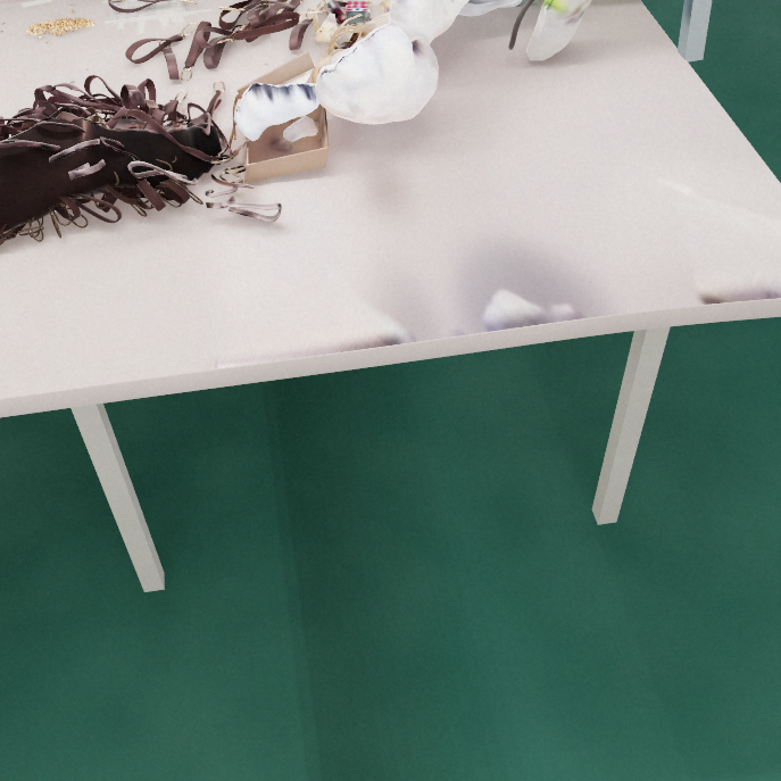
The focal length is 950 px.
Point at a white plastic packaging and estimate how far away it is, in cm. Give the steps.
Pixel: (264, 101)
Edge pixels: (235, 121), (310, 83)
Apparent size = √((310 − 235)² + (121 − 83)²) = 84 px
Actual size ≈ 15.4 cm
Distance = focal length × actual size ÷ apparent size = 950 × 15.4 ÷ 84 = 174.2 cm
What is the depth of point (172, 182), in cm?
167.9
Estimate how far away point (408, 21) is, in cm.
181.8
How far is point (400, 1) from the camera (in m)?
1.804
